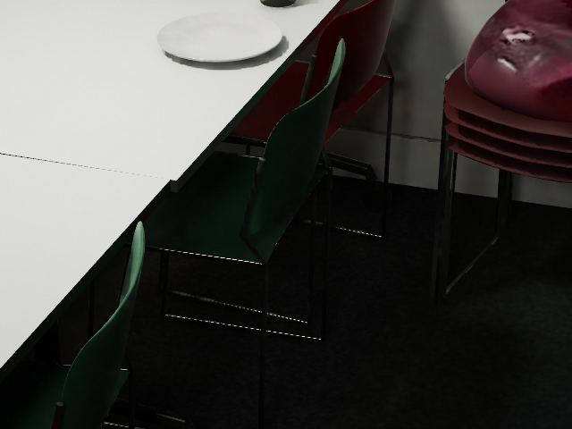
Point 18,352 sits 280 centimetres from the camera.
The segment joining point 18,352 and the large white plate at 248,33 has a length of 128 centimetres.
Relative to the camera, point 329,146 sits at a depth of 491 centimetres.
The camera's distance to the large white plate at 248,33 comes out to 389 centimetres.
In this image, the depth of point 336,51 is roughly 384 centimetres.
Point 251,1 sits 407 centimetres from the camera.
Measured from the camera, point 181,202 is 387 centimetres away.
The direct distance between point 298,9 and point 329,146 works out to 92 centimetres.
